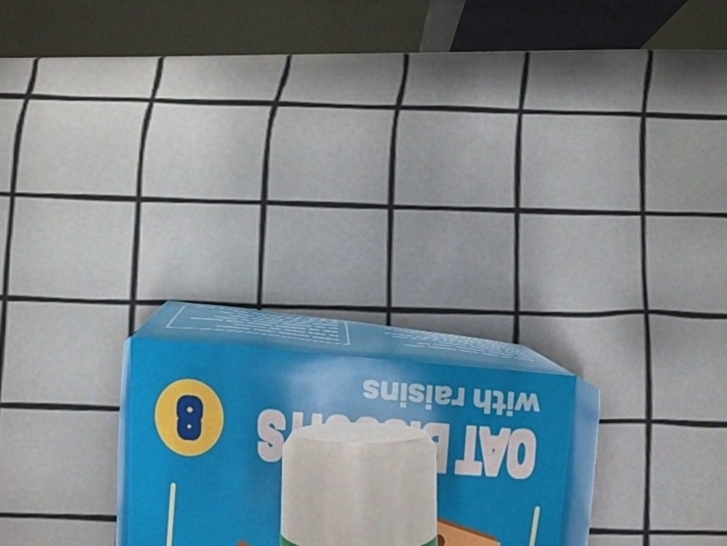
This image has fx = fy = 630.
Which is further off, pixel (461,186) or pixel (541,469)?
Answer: Pixel (461,186).
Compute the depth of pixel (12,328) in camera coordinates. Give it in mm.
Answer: 232 mm.
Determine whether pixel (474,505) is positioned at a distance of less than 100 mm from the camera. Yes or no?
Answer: No.
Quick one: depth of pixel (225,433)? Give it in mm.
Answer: 184 mm.
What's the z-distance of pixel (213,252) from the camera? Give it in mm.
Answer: 236 mm.
